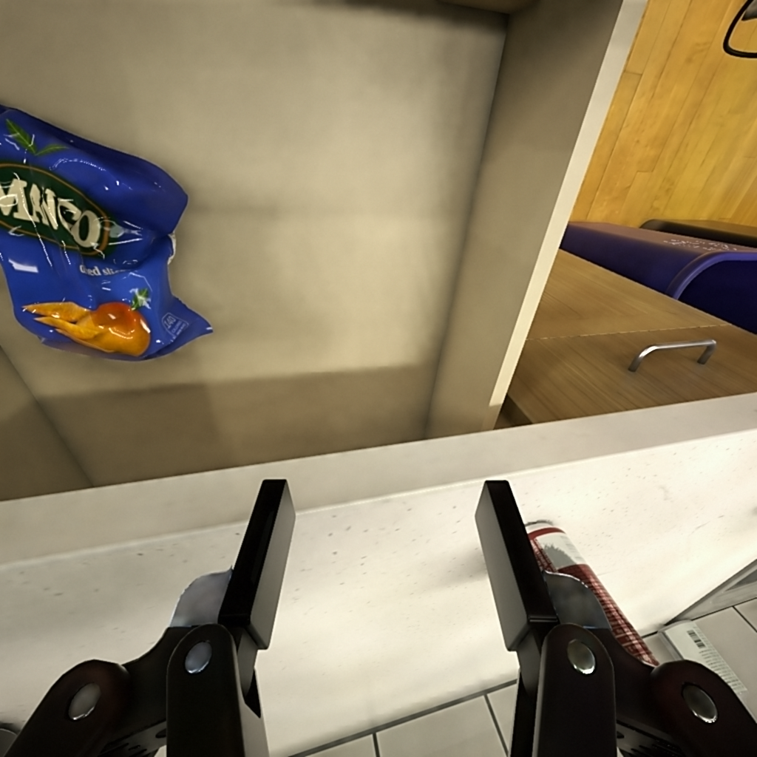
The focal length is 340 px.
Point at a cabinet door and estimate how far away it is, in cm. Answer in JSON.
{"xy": [567, 304], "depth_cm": 51.8}
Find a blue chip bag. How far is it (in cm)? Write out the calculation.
Location: (111, 292)
Opposite edges: (106, 147), (106, 358)
Apparent size = 358 - 147 = 211 px
True size: about 11.0 cm
Distance = focal length * true size / apparent size = 340 * 11.0 / 211 = 17.7 cm
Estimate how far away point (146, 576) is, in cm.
17.7
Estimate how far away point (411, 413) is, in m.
0.39
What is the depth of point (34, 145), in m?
0.16
